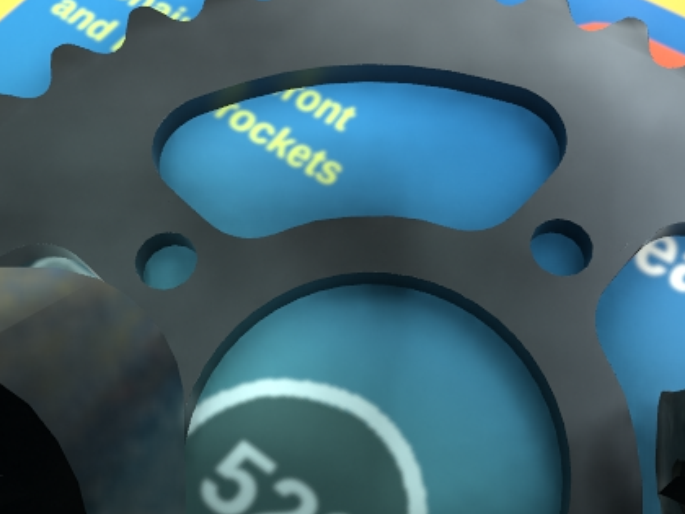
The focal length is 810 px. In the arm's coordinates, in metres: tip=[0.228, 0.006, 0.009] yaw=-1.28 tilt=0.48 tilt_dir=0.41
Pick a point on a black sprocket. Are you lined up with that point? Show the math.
Black sprocket: at (30, 194)
Where the gripper would land: (313, 456)
Gap right in the image ≈ -0.049 m
Gap up in the image ≈ 0.044 m
Image right, in the arm's axes = (cos(yaw), sin(yaw)) = (cos(-1.28), sin(-1.28)) = (0.287, -0.958)
Image up, in the arm's axes = (-sin(yaw), cos(yaw)) = (0.958, 0.287)
Move = gap right × image right + gap up × image up = -0.049 × (0.287, -0.958) + 0.044 × (0.958, 0.287) = (0.028, 0.060) m
Goal = tip + move = (0.228, 0.006) + (0.028, 0.060) = (0.256, 0.066) m
Length of the move = √(0.028² + 0.060²) = 0.066 m
Lined up (within 0.02 m)? 0.066 ≥ 0.02, so no
